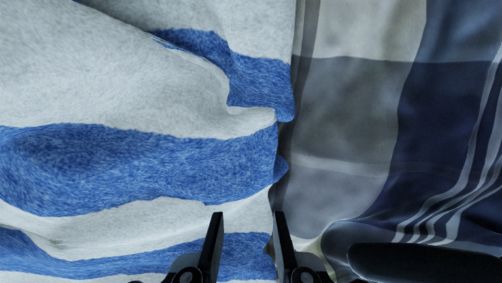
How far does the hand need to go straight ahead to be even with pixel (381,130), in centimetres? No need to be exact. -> 3 cm.
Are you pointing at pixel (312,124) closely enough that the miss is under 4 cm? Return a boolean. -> False
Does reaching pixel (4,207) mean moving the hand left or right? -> Left.
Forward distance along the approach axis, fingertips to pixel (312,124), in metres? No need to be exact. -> 0.04 m.
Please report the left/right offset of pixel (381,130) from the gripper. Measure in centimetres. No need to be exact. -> Right by 10 cm.
